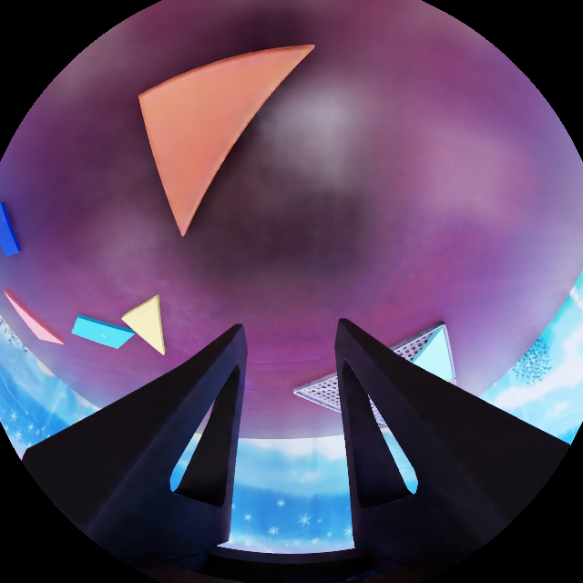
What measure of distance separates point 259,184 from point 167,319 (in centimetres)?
10.7

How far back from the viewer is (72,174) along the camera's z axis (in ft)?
0.203

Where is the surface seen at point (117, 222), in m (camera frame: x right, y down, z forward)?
(-0.090, -0.036, 0.085)

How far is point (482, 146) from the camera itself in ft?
0.197

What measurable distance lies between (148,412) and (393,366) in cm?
4.6

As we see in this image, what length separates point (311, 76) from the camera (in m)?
0.052

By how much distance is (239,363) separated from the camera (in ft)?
0.228

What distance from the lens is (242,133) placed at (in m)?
0.066

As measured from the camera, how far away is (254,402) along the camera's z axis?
221 millimetres

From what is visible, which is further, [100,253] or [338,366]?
[100,253]

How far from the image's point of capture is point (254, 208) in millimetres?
87

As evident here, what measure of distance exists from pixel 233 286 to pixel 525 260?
8.49 inches

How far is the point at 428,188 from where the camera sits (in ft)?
0.258

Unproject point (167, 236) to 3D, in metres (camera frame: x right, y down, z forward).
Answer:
(-0.060, -0.027, 0.093)

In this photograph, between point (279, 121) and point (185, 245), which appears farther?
point (185, 245)

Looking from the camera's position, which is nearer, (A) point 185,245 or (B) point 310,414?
(A) point 185,245

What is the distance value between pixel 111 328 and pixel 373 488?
0.194m

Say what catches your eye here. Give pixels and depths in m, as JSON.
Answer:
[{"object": "yellow triangle", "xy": [137, 321], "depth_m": 0.127}, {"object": "large pink triangle", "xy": [47, 333], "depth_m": 0.151}, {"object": "perforated tray", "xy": [321, 400], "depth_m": 0.217}, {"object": "orange triangle", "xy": [213, 105], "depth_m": 0.055}, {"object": "blue parallelogram", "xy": [117, 333], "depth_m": 0.138}]
